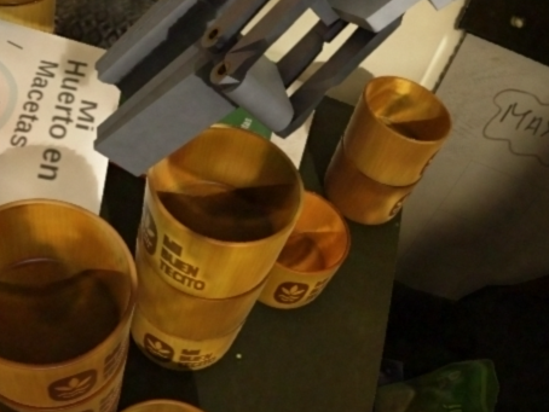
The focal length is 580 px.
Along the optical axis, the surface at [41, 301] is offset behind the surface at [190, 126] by 8.3cm.
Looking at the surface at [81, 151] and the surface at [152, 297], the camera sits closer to the surface at [152, 297].
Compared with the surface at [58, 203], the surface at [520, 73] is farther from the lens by 30.4cm.
